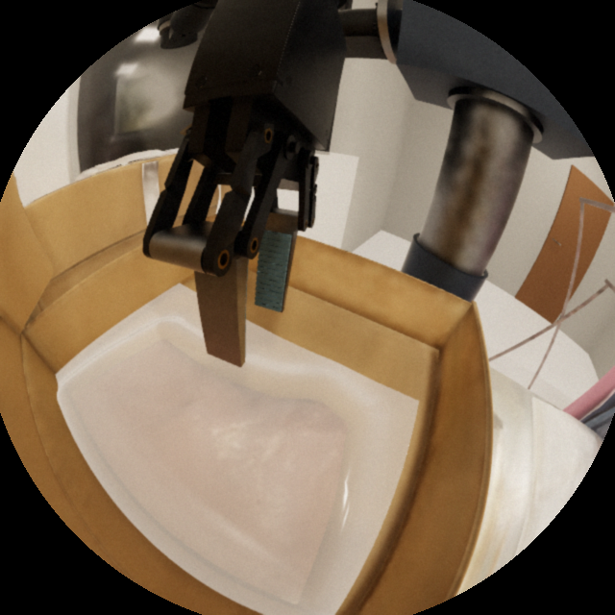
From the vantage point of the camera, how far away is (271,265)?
154 millimetres

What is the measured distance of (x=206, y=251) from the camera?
5.8cm

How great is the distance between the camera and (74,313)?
0.146m

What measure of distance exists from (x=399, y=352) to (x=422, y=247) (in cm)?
18.5

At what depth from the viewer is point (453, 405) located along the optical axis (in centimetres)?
15.4

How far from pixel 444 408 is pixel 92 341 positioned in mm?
384

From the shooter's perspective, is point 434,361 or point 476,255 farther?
point 476,255

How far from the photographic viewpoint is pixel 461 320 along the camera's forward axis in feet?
0.707

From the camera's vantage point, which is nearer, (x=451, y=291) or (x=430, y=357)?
(x=430, y=357)

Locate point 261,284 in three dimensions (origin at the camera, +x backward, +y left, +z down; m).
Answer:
(-0.163, 0.034, -0.017)

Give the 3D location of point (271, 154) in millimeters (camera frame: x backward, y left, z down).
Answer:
(-73, 14, -60)

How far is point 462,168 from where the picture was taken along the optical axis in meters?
0.214

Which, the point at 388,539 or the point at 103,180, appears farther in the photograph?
the point at 103,180

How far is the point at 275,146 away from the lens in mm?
72

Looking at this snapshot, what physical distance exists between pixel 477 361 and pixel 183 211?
39.3 centimetres

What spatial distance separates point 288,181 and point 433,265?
0.286m

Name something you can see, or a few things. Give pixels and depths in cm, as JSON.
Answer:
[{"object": "clothes rack", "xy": [559, 320], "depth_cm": 70.3}]

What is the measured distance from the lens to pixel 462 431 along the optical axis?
4.67 inches
